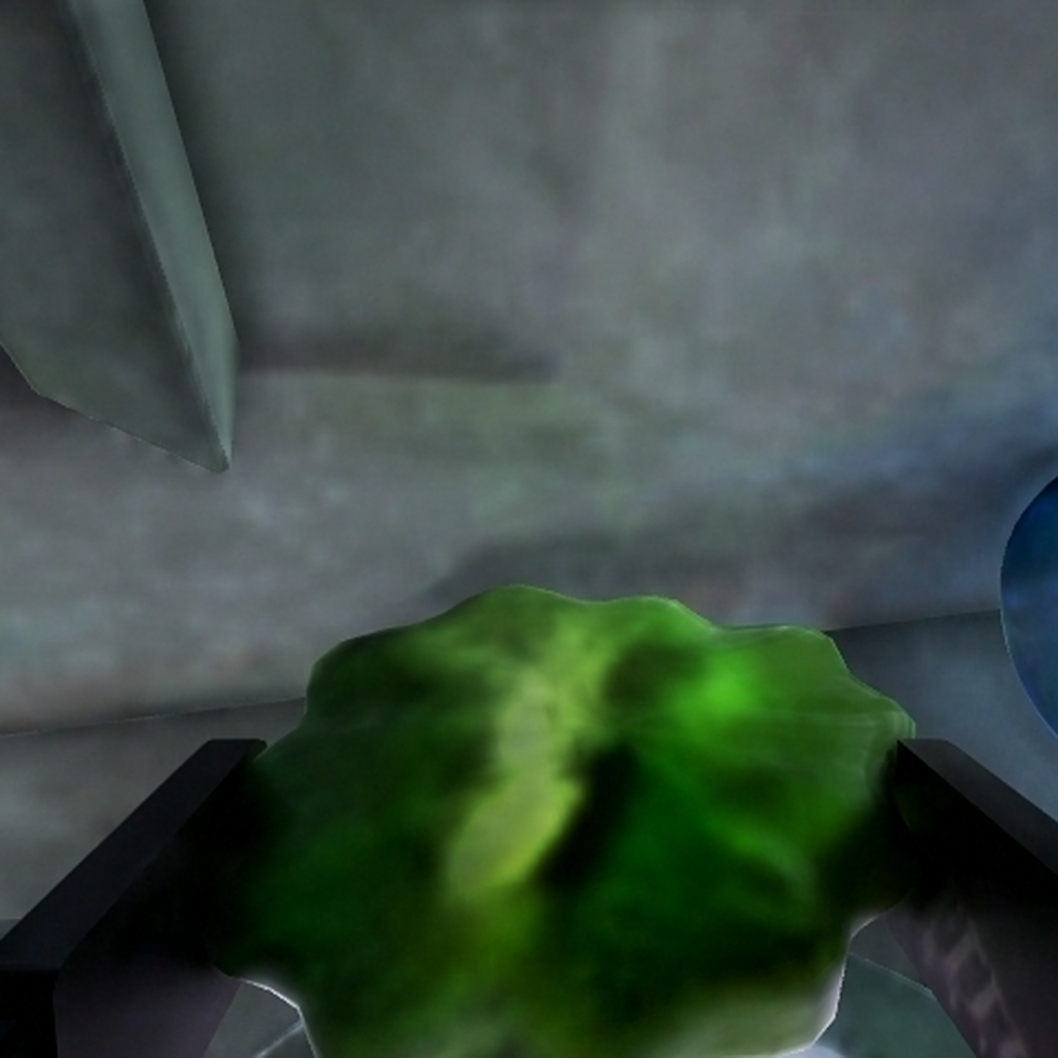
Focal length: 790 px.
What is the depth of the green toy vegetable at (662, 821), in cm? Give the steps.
Physical size ≈ 6.2 cm
Edge pixels: (247, 821), (903, 821)
Size in the image = 903 − 247 = 656 px
Distance = focal length × physical size / size in the image = 790 × 6.2 / 656 = 7.5 cm
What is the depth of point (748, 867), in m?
0.068
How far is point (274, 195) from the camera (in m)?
0.071
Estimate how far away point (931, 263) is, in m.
0.090
